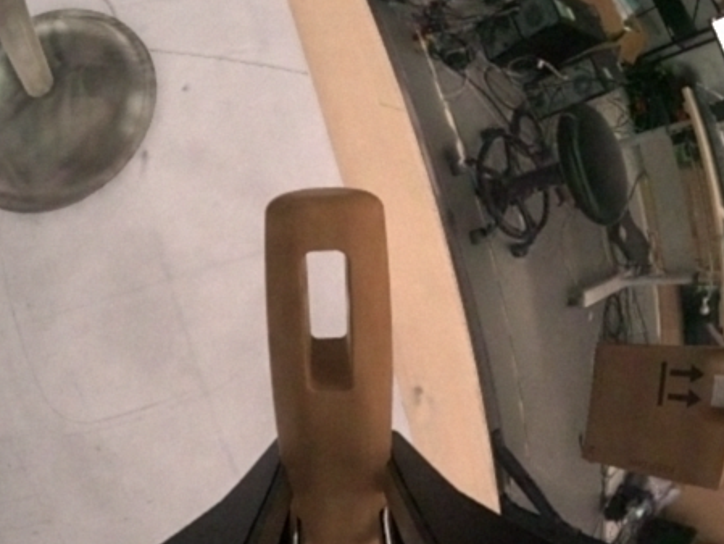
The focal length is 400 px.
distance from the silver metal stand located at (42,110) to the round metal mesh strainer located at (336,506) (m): 0.24
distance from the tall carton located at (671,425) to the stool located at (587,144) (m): 1.12
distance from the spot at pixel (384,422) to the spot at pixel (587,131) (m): 0.98
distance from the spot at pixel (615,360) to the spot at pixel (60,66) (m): 1.80
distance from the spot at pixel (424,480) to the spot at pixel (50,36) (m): 0.29
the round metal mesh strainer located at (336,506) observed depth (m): 0.07
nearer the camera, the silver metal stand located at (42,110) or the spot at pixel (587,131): silver metal stand located at (42,110)
